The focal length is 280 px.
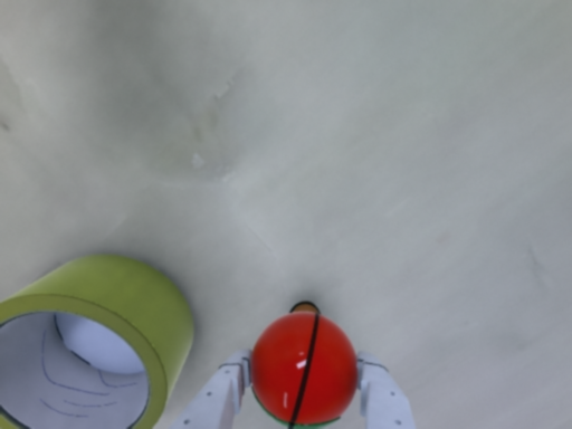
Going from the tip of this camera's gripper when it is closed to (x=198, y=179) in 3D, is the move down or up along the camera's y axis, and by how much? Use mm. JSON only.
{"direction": "up", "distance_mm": 75}

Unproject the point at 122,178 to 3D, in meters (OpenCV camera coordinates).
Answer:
(-0.092, -0.020, 0.157)

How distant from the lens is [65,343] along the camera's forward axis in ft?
0.599

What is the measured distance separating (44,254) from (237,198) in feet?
0.403

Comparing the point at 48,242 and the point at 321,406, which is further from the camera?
the point at 48,242

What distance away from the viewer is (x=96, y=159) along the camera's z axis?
0.154 meters

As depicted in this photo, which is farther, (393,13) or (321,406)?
(393,13)

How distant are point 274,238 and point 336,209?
1.62 inches

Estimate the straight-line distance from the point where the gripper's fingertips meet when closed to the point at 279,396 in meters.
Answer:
0.020

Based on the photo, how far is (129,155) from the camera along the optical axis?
6.06 inches

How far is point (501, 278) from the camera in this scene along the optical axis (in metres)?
0.178

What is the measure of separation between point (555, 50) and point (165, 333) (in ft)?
0.816

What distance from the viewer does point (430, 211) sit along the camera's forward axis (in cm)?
16.5

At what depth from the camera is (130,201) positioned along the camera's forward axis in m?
0.161

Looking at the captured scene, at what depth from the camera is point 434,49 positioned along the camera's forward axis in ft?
0.467

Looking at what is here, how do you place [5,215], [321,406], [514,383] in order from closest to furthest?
[321,406]
[5,215]
[514,383]

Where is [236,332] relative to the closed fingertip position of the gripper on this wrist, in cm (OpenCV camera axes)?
(-3.3, 2.3, 7.6)

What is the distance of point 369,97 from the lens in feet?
0.485

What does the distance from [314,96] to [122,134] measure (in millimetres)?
105

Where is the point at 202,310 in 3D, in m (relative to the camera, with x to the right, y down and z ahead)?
(-0.054, 0.062, 0.181)

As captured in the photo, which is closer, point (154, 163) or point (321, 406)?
point (321, 406)

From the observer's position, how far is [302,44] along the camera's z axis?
141 mm

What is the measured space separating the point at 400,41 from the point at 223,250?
0.148 m

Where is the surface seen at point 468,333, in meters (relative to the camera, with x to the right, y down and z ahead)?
(0.124, 0.080, 0.189)

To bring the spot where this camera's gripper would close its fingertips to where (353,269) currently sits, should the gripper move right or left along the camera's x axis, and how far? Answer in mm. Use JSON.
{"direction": "right", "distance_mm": 42}

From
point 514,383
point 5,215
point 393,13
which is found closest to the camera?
point 393,13

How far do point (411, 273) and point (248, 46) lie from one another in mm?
160
